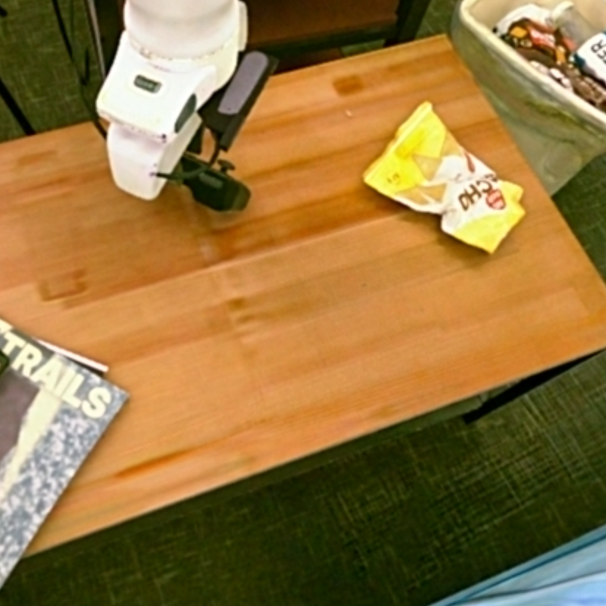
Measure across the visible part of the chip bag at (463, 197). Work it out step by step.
Real span ≈ 16.5 cm
Endpoints: (394, 139), (506, 233)
Span in pixels = √((506 - 394)² + (233 - 139)²) = 146 px
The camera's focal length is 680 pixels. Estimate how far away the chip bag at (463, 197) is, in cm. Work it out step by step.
Depth = focal length × real span / span in pixels = 680 × 16.5 / 146 = 76.8 cm
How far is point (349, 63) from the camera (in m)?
0.891
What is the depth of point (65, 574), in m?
1.026
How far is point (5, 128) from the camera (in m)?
1.381
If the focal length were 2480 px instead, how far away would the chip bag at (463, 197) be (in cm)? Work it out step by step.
Depth = focal length × real span / span in pixels = 2480 × 16.5 / 146 = 280.3 cm
